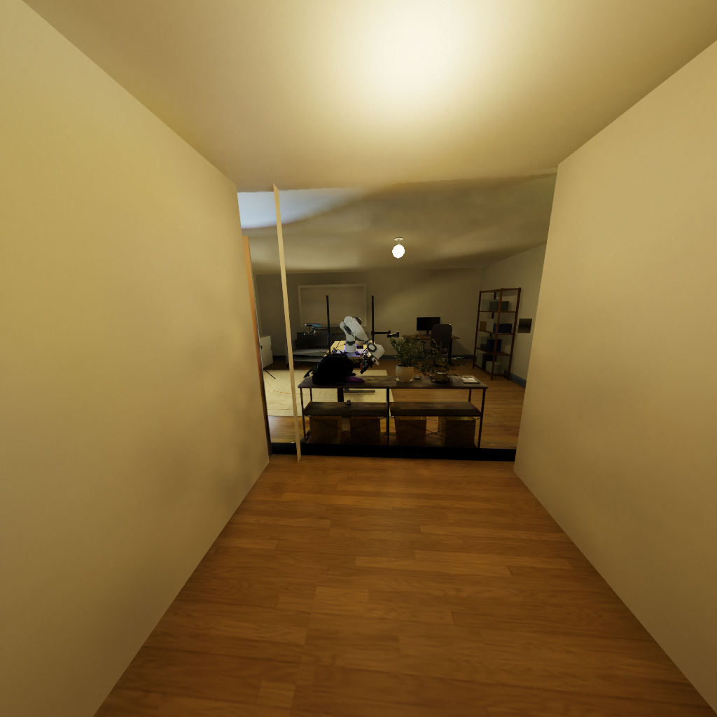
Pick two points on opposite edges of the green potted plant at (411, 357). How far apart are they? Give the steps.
Real size ~ 38.8 cm
Endpoints: (408, 334), (413, 373)
Apparent size = sqrt((413 - 408)**2 + (373 - 334)**2) = 39 px
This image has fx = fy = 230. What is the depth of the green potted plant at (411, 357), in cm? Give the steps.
Depth = focal length * real size / apparent size = 230 * 38.8 / 39 = 228.8 cm
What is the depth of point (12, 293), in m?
0.681
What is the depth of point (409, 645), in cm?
104.4
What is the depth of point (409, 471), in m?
2.142
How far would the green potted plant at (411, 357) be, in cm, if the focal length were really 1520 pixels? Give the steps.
Depth = focal length * real size / apparent size = 1520 * 38.8 / 39 = 1512.2 cm
